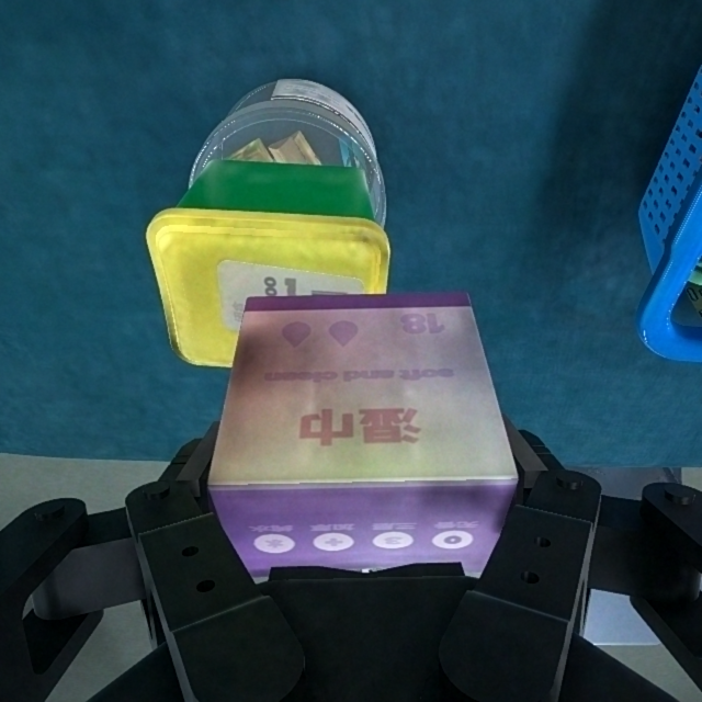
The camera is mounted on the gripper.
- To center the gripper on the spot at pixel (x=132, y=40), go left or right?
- Left.
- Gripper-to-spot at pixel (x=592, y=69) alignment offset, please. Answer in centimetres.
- Right 13.1 cm, up 14.0 cm.
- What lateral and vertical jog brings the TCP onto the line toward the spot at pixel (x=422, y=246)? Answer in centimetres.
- Right 4.6 cm, up 4.1 cm.
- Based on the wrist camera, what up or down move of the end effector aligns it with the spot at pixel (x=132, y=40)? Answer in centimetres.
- Up 15.2 cm.
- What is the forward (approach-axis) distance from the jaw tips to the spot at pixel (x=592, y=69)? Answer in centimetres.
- Approximately 18.7 cm.
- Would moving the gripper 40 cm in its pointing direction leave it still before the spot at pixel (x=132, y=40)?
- Nope.
